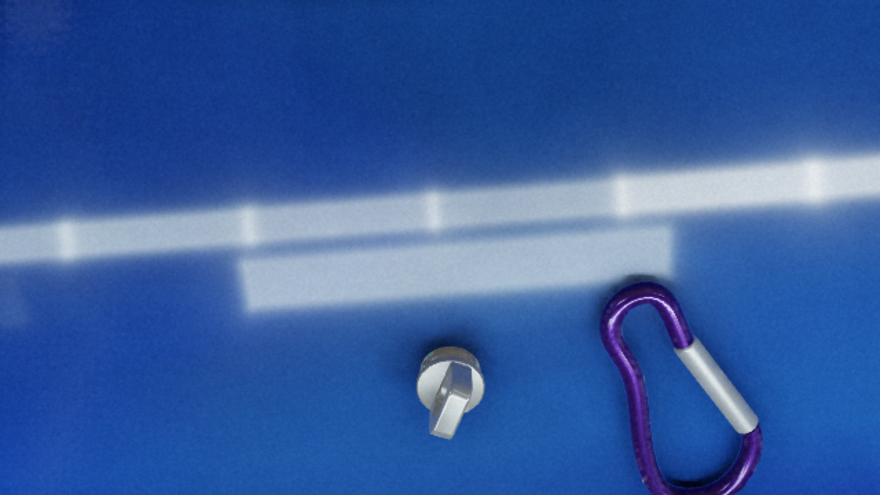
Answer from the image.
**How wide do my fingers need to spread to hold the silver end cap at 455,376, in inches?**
About 0.4 inches

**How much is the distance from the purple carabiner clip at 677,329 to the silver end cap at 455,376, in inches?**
About 1.4 inches

